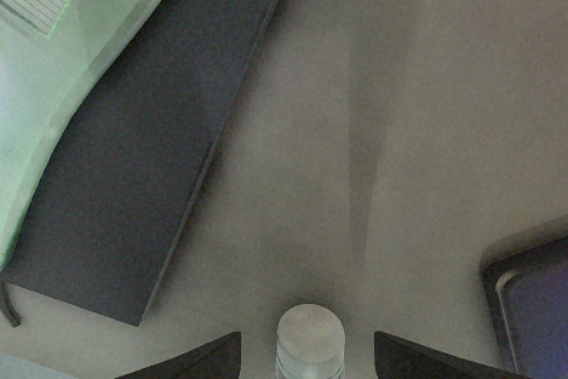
[request] What's the sideways correction so the jaws line up with pixel [499, 229]?
[reply] 0.083 m right, approximately.
[request] What's the sideways correction so the jaws line up with pixel [430, 310]?
[reply] 0.061 m right, approximately.
[request] What's the sideways correction so the jaws line up with pixel [323, 234]?
[reply] 0.008 m right, approximately.
